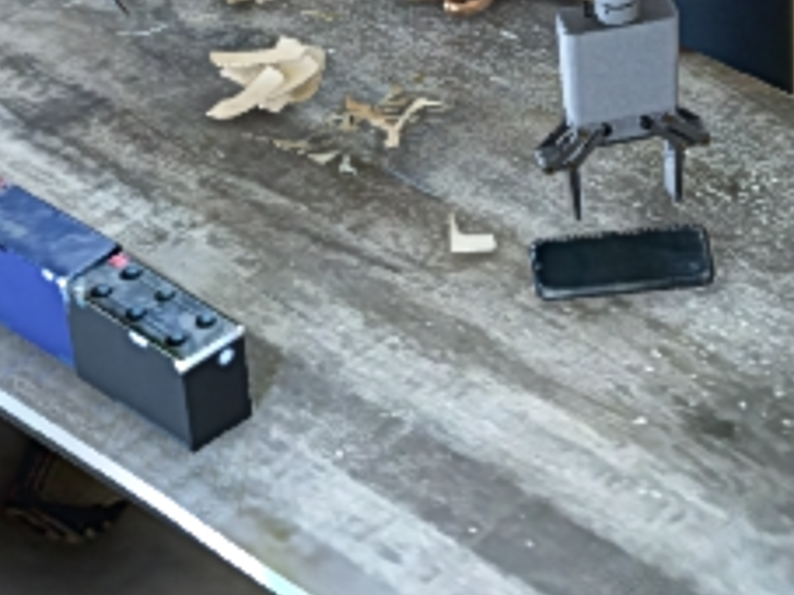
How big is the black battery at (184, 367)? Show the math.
Actual size ≈ 19.1 cm
Edge pixels: (64, 287), (255, 414)
Size in pixels = sqrt((255 - 64)^2 + (414 - 287)^2) = 229 px
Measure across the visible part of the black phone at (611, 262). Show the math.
Actual size ≈ 15.7 cm
Edge pixels: (532, 270), (713, 253)
Size in pixels = sqrt((713 - 532)^2 + (270 - 253)^2) = 182 px
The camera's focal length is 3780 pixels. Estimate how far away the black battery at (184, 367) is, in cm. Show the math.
Distance = focal length * actual size / size in pixels = 3780 * 19.1 / 229 = 315.3 cm
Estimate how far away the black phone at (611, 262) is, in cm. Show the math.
Distance = focal length * actual size / size in pixels = 3780 * 15.7 / 182 = 326.1 cm
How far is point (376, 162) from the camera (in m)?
3.430
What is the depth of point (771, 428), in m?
3.096
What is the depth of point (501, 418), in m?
3.132
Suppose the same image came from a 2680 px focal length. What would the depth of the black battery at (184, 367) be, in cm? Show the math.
Distance = focal length * actual size / size in pixels = 2680 * 19.1 / 229 = 223.5 cm
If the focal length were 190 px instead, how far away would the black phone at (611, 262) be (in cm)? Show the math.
Distance = focal length * actual size / size in pixels = 190 * 15.7 / 182 = 16.4 cm
